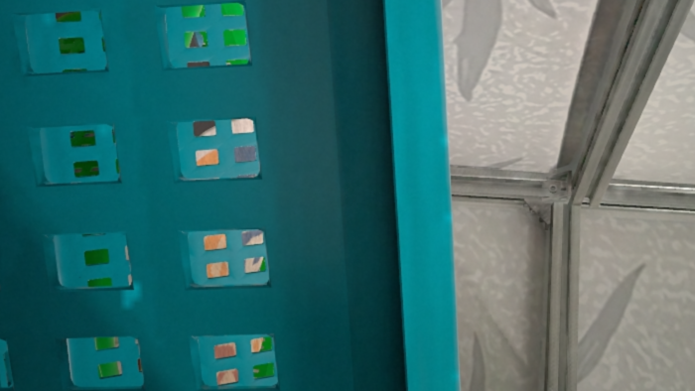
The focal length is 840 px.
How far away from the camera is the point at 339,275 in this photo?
0.08 metres

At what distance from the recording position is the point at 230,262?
31.5 cm

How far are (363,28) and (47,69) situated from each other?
23.7 cm

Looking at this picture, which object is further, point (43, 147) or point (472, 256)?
point (472, 256)

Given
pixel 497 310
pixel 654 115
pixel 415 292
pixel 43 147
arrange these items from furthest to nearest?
pixel 497 310 > pixel 654 115 > pixel 43 147 > pixel 415 292

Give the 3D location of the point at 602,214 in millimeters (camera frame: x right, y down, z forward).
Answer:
(284, 22, 917)

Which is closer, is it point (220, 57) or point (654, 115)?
point (220, 57)

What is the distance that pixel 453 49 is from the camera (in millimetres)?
729

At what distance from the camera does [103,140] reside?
29.6 centimetres

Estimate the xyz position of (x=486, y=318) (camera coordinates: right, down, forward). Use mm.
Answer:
(149, 132, 892)

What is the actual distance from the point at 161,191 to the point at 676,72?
70.7 cm

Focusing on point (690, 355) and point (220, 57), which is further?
point (690, 355)

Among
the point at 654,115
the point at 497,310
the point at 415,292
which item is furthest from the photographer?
the point at 497,310

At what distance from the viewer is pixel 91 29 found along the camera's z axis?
28.9 cm

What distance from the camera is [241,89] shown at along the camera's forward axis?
3.06 inches

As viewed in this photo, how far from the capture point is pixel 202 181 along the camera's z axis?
8.0 cm

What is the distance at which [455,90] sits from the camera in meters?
0.79

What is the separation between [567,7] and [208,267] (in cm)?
35.6

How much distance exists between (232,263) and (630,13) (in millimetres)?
456

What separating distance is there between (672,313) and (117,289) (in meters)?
0.88

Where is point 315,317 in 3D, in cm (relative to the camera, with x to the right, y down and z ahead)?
(-0.3, 1.2, 8.1)

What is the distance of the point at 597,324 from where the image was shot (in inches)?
34.50

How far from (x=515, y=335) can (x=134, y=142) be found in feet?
2.76
